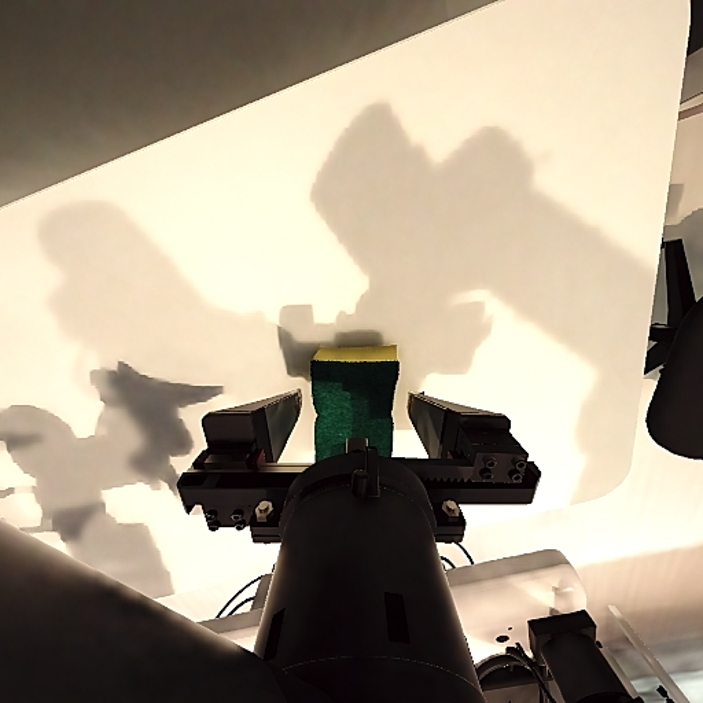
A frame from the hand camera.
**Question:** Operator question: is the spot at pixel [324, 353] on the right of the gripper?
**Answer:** no

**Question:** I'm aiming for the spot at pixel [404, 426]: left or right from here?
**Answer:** right

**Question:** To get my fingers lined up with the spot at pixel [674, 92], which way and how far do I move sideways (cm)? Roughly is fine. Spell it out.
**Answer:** twenty-one centimetres right

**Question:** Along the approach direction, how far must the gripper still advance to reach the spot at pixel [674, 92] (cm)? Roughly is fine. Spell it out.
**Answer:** two centimetres

